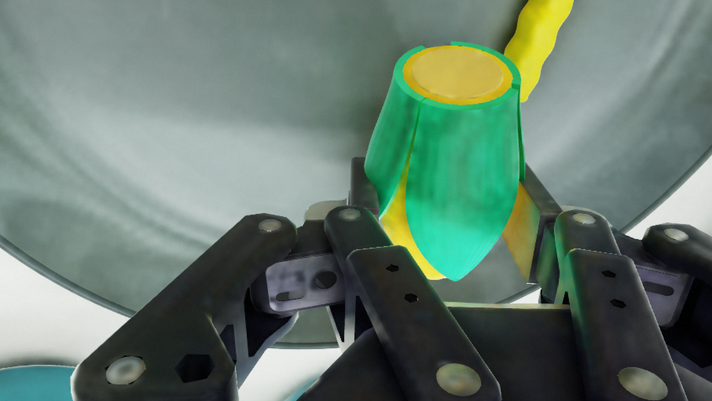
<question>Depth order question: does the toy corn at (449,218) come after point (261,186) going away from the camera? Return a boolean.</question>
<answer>False</answer>
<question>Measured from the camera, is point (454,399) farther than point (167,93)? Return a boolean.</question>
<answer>False</answer>
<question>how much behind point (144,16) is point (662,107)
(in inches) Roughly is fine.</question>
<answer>2 in.</answer>
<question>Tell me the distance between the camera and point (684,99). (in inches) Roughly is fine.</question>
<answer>7 in.</answer>
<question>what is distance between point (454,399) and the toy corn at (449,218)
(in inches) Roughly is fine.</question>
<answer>3 in.</answer>
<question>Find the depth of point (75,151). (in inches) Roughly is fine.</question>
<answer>6 in.</answer>
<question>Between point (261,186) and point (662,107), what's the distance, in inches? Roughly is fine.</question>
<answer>6 in.</answer>
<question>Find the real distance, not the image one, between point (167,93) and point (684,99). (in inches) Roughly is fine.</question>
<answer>7 in.</answer>
